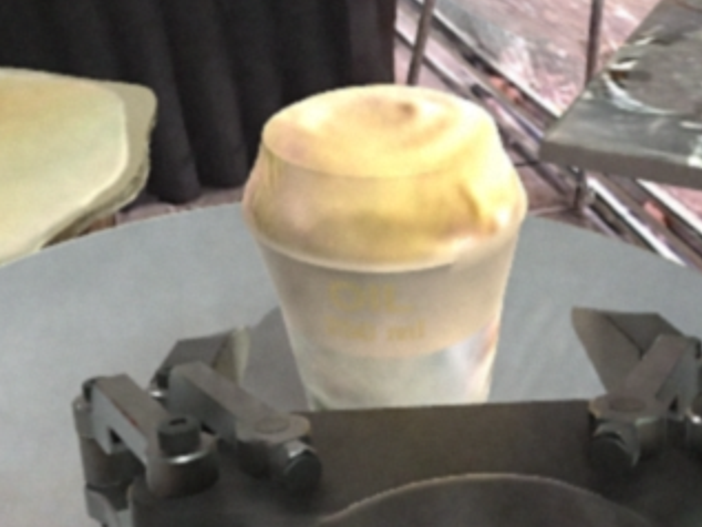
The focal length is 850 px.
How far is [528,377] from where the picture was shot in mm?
283

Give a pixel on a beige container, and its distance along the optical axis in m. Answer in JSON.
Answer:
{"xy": [384, 300], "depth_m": 0.209}

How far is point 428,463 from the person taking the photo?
4.83 inches

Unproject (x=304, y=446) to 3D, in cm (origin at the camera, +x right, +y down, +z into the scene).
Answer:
(-0.6, 2.5, 11.7)

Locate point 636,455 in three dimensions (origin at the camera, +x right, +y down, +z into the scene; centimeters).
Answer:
(4.0, 2.7, 11.6)

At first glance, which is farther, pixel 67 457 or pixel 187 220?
pixel 187 220

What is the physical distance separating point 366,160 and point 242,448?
9.8 centimetres

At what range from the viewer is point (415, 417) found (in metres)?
0.139

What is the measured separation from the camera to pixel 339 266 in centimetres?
20.4

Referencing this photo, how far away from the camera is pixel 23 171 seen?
539 millimetres

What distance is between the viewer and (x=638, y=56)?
549 mm

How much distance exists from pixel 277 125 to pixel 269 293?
0.120 meters

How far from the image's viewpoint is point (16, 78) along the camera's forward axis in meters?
0.701

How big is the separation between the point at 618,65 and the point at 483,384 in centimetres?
35.8

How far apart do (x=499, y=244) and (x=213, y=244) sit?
0.183 meters

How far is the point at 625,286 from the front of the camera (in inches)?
12.67

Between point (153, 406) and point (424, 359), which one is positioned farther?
point (424, 359)

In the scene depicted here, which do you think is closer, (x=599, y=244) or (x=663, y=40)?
(x=599, y=244)
